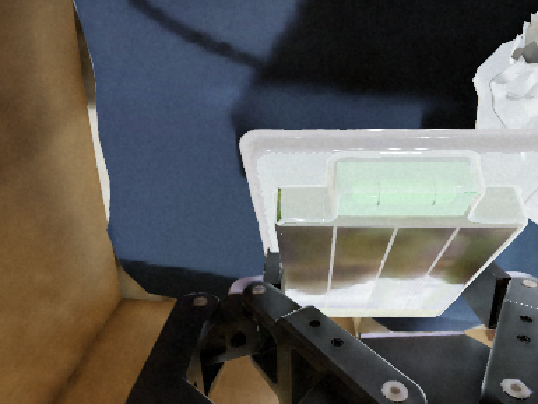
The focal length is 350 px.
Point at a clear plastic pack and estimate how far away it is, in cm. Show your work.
Pixel: (375, 222)
Edges: (258, 224), (528, 221)
Apparent size = √((528 − 258)² + (224 − 221)²) = 270 px
Real size ≈ 8.9 cm
Distance = focal length × real size ÷ apparent size = 350 × 8.9 ÷ 270 = 11.5 cm
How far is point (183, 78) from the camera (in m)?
0.177
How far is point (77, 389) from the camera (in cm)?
21.3
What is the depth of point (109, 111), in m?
0.190
